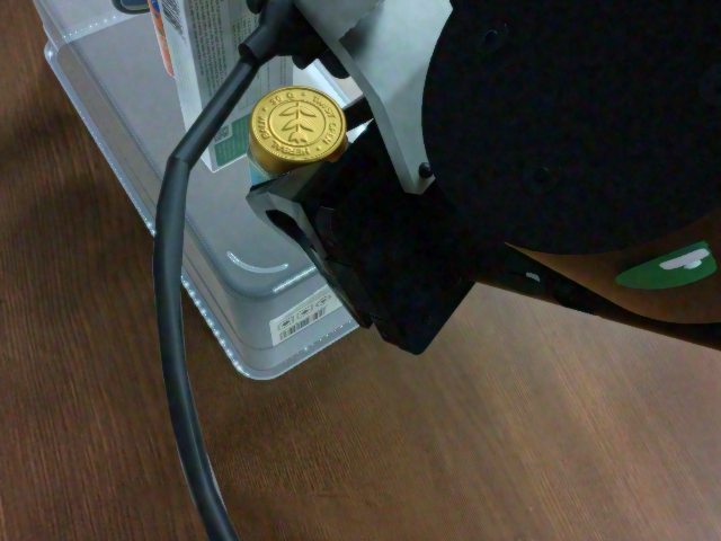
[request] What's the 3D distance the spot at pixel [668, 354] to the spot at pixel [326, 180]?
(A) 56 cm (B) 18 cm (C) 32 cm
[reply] C
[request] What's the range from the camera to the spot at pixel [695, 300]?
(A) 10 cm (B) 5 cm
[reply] A
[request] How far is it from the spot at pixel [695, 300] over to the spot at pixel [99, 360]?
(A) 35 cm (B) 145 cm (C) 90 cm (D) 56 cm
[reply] A
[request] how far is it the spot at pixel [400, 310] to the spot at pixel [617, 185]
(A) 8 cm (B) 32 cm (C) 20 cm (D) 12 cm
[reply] D
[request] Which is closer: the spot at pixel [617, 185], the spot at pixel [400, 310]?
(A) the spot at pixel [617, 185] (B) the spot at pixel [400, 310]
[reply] A
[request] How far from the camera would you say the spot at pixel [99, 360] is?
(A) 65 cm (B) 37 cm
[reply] B
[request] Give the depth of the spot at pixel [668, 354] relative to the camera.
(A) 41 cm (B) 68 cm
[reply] A
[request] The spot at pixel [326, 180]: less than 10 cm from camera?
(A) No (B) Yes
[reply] A
